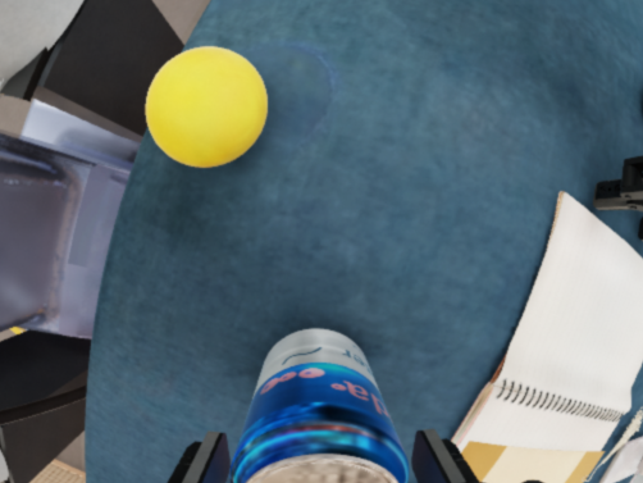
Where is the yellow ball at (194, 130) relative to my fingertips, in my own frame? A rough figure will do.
left by 2 inches, up by 5 inches and forward by 1 inch
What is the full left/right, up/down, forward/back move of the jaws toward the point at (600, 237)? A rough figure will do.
right by 9 inches, up by 3 inches and forward by 3 inches
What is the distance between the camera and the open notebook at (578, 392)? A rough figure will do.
7 inches
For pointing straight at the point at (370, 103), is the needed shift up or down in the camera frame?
up
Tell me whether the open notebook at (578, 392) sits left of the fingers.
no
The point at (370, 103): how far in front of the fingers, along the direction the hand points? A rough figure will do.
3 inches
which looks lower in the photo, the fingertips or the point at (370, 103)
the fingertips
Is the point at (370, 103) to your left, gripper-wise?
no
